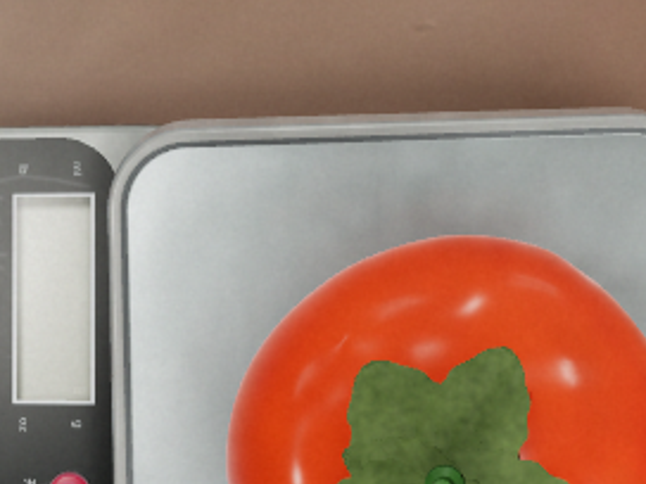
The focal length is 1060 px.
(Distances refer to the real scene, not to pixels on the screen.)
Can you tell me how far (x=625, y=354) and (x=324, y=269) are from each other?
8.5 cm

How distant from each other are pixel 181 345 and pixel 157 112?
2.96 inches

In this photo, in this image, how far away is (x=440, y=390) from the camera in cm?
18.6

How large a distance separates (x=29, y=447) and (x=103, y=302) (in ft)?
0.137

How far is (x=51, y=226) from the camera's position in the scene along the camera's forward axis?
0.275m

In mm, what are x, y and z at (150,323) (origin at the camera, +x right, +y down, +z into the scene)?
(-41, 20, 256)

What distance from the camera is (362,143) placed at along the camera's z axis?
0.835ft

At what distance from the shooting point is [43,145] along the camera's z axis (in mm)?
276

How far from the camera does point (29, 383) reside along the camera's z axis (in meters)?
0.273

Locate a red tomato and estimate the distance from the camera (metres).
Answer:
[402,461], 0.188 metres

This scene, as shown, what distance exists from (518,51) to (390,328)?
129 millimetres

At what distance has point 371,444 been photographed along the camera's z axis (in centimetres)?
18.7

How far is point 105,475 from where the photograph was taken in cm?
27.0

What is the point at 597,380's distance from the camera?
0.616ft

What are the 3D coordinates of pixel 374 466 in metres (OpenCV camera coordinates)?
(0.009, 0.040, 0.186)
